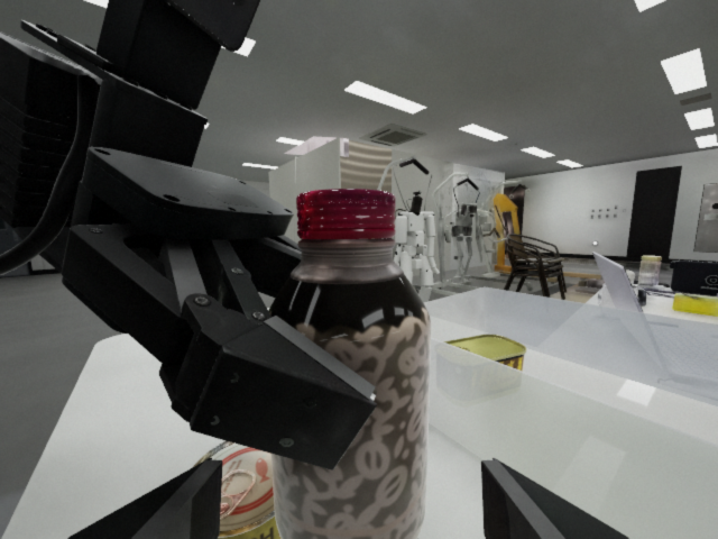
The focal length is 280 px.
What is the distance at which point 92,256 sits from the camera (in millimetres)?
81

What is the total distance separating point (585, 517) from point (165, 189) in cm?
16.1

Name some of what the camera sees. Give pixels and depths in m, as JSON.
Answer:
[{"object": "laptop", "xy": [634, 300], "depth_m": 0.556}, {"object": "yellow block", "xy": [703, 303], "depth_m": 0.916}, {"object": "jar", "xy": [653, 263], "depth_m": 1.270}]

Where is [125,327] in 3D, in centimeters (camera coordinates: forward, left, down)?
(8.0, 6.7, 1.7)

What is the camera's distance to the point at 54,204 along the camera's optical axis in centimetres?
11.7

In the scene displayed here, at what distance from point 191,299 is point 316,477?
0.222 feet

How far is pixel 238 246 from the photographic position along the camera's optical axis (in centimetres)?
12.9

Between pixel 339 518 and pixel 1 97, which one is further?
pixel 1 97

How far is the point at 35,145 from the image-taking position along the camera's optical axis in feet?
0.445

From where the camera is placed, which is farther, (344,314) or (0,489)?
(0,489)

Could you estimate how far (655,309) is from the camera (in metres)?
0.993

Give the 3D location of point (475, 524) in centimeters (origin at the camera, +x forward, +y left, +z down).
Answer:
(18.3, -7.6, 16.7)

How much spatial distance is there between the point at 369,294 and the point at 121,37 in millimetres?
141

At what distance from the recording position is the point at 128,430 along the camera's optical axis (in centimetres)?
27.4

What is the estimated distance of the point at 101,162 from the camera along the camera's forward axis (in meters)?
0.091

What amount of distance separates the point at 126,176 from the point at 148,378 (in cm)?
38.9

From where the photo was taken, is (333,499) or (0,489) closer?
(333,499)

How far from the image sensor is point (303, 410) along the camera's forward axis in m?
0.071
